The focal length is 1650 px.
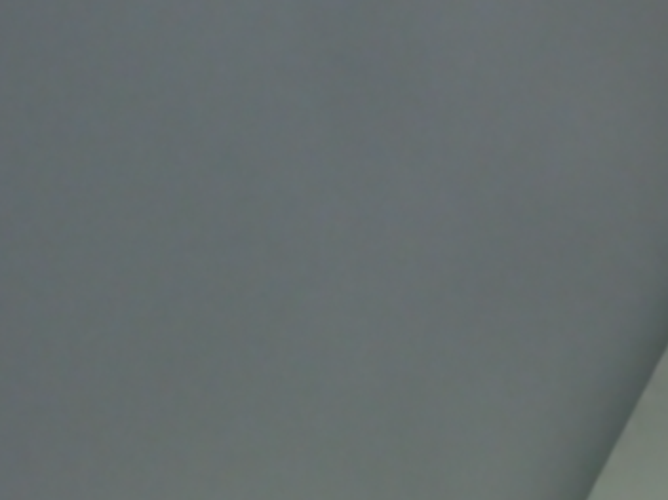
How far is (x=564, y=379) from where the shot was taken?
3.998 ft

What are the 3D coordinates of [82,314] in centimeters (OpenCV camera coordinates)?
(-14.5, 3.7, 97.8)

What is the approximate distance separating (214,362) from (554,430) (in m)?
0.31

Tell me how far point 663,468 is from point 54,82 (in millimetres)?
541

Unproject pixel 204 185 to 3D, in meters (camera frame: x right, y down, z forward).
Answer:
(-0.079, -0.040, 1.020)

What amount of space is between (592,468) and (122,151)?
0.47 metres

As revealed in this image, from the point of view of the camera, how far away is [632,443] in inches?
48.99

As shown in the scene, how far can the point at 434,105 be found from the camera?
3.690 feet

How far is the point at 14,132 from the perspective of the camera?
943mm

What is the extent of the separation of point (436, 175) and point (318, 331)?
0.14m

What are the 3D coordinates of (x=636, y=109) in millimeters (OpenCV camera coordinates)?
(231, -108, 1245)

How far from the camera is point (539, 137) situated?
3.891ft

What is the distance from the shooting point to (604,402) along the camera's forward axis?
1.25m

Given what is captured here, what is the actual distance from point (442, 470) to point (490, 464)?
0.04 metres

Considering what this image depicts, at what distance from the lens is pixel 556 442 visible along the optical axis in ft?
4.00

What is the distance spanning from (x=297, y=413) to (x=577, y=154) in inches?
11.85

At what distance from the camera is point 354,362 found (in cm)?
110.0

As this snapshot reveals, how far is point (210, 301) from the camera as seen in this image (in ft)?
3.38
